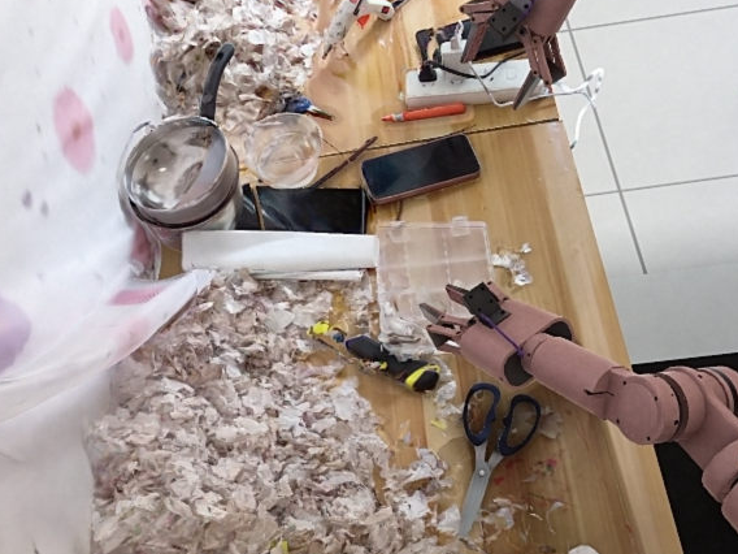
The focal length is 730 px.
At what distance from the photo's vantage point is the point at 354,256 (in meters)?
0.96

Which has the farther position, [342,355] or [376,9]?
[376,9]

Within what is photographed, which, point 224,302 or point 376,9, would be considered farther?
point 376,9

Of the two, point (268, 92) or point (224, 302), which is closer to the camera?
point (224, 302)

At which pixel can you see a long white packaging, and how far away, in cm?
(302, 264), 95.7 cm

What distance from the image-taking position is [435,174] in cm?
102.5

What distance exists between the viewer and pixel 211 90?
103.0 centimetres

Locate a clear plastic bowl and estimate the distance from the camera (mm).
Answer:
(279, 160), 1080 mm

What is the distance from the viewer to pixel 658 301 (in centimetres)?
171.1

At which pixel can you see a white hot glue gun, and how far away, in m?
(351, 5), 1.124 m

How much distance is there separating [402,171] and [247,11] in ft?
1.31

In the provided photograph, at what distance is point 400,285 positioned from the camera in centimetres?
93.1

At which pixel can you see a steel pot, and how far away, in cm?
(185, 167), 98.1 cm

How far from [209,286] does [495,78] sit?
0.51 meters

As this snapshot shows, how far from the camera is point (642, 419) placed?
57.0cm

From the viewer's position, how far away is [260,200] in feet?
3.42

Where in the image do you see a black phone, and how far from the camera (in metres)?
(446, 165), 1.032 metres

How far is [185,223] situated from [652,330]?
117.4cm

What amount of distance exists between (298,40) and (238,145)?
221 millimetres

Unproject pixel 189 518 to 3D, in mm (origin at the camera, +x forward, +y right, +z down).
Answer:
(710, -178, 238)

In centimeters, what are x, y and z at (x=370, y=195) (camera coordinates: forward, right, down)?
(101.9, 0.3, -11.3)

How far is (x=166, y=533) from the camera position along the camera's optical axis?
2.363ft
